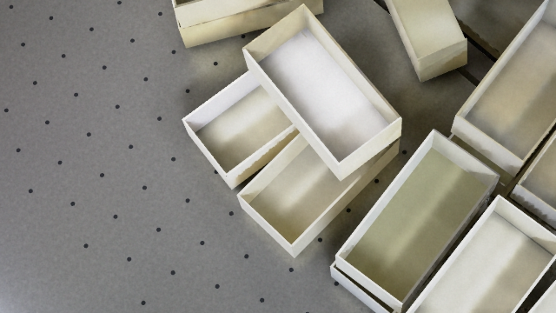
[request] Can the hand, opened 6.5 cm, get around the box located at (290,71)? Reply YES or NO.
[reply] NO
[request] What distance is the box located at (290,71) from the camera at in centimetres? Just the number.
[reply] 118.2
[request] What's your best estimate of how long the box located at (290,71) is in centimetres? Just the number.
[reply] 16.4
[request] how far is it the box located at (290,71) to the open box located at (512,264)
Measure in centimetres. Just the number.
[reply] 29.3
